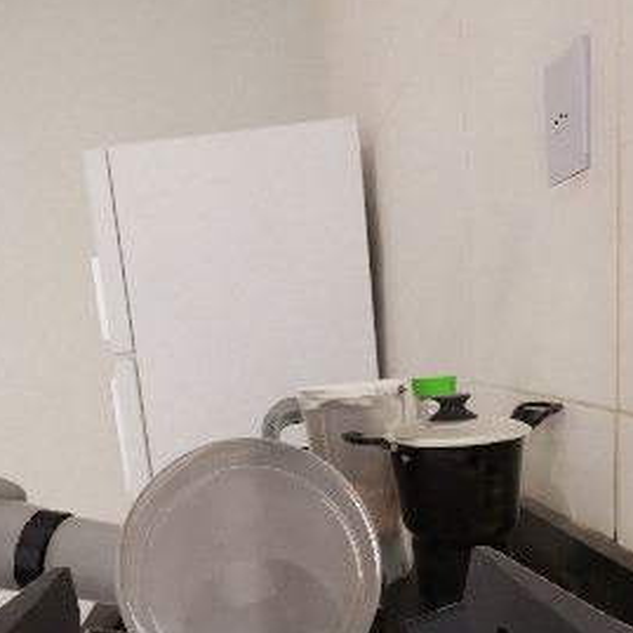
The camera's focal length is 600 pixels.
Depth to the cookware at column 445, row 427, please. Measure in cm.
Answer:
Its depth is about 62.2 cm.
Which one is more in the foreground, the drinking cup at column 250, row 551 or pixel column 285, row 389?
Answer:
That's the drinking cup at column 250, row 551.
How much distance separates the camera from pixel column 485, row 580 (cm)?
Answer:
Roughly 10.2 cm.
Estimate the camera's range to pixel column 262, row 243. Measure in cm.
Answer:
Roughly 148.2 cm.
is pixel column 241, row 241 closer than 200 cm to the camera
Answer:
Yes.
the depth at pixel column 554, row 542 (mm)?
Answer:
Roughly 644 mm from the viewpoint.
